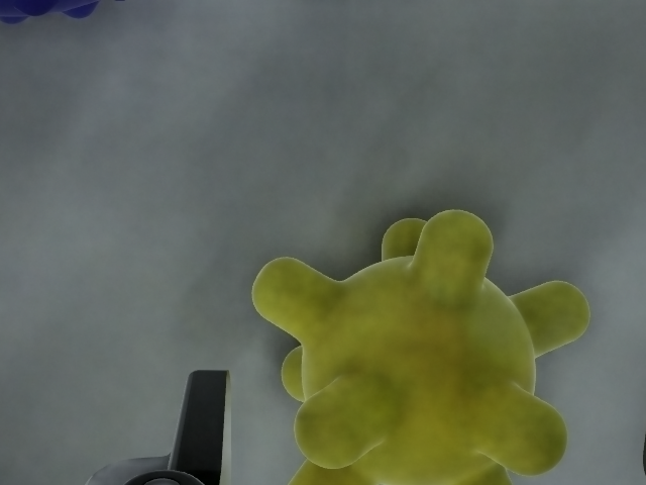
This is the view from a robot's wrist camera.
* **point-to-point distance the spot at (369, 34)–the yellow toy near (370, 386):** 86 mm
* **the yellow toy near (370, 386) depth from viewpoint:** 170 mm
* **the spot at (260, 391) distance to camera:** 227 mm
